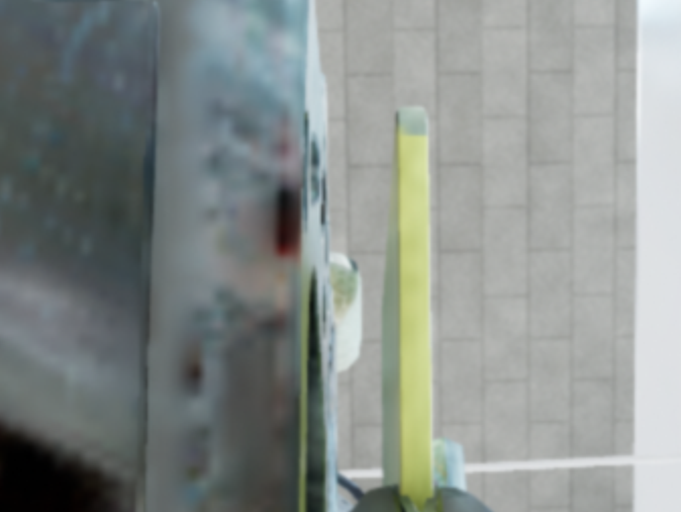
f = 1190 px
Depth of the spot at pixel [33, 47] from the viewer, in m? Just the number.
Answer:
0.131
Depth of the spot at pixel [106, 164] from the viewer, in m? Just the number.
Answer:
0.128
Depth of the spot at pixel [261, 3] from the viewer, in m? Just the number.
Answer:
0.133
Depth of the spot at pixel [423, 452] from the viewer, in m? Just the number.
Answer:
0.102
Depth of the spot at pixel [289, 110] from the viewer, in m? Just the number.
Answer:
0.130
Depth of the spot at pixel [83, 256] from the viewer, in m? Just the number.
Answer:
0.125
